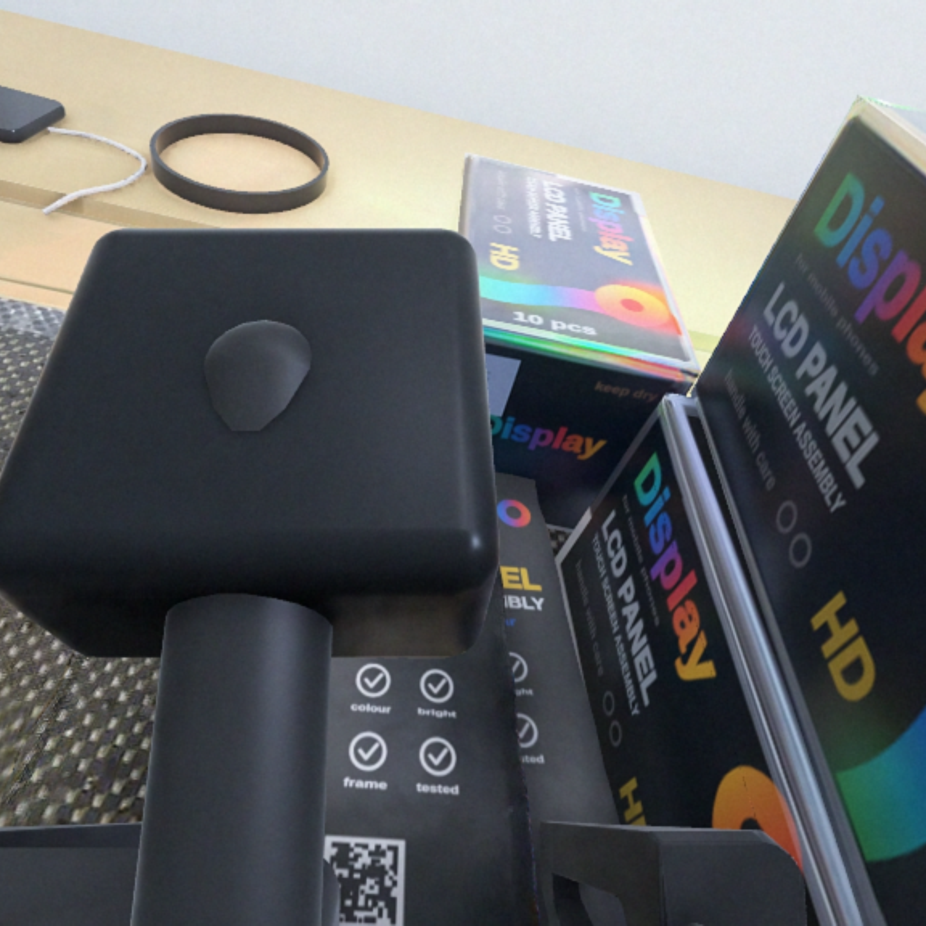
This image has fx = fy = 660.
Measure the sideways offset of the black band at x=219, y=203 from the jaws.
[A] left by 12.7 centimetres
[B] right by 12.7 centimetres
[A] left by 12.7 centimetres

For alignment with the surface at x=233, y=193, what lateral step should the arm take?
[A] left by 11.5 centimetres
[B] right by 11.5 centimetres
[A] left by 11.5 centimetres

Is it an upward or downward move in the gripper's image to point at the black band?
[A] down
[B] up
[B] up

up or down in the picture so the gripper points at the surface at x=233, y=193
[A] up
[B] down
[A] up

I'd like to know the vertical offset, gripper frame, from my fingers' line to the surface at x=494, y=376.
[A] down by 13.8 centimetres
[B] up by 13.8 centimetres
[B] up by 13.8 centimetres

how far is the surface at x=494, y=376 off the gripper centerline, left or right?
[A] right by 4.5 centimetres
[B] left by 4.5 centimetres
[A] right by 4.5 centimetres

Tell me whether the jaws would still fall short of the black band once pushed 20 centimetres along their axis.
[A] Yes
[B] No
[A] Yes

